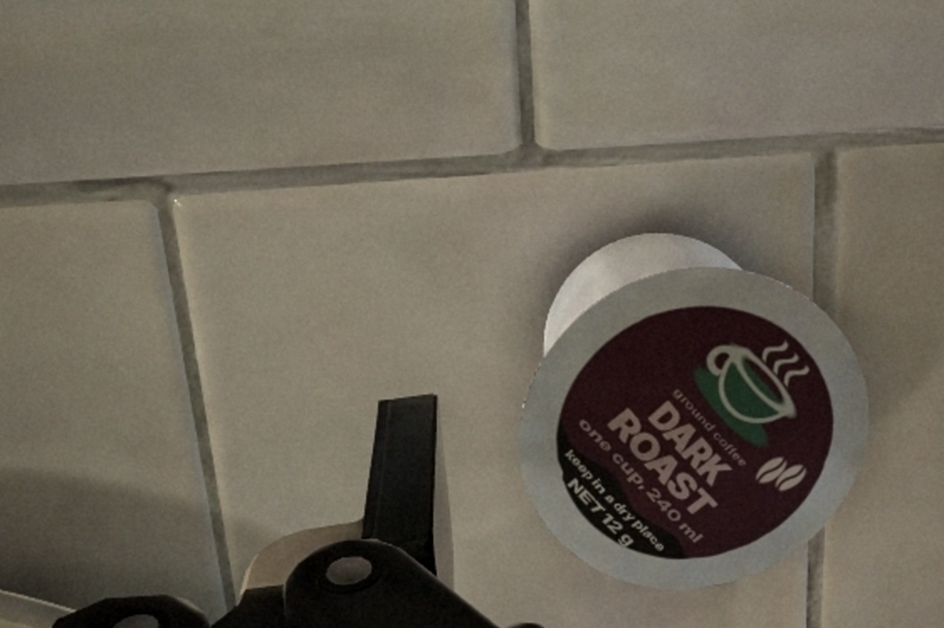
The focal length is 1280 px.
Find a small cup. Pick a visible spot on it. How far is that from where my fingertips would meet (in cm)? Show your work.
Where the fingertips would meet: pixel (704, 413), depth ≈ 16.8 cm
Small cup: pixel (649, 462), depth ≈ 18.4 cm
Forward = object depth - fingertip depth = 18.4 - 16.8 = 1.6 cm
Right of the fingertips ≈ -0.6 cm
Down from the fingertips ≈ 0.8 cm
Straight-line distance = √(forward² + right² + down²) = √(1.6² + (-0.6)² + 0.8²) = 1.9 cm
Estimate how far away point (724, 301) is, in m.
0.176
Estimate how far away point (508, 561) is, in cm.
24.2
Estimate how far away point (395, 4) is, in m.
0.201
